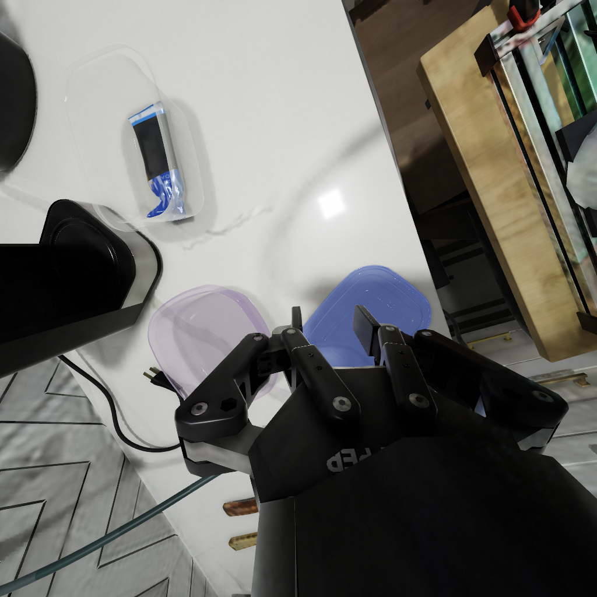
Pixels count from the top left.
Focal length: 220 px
how far away is the rectangular clear container seen at <117, 199> from the camera in this shot
0.251 m.
how far away is the dark wooden spoon seen at <229, 508> from the camera in this shot
0.407 m.
how far away is the power cord seen at <90, 379> from the camera in this shot
0.384 m.
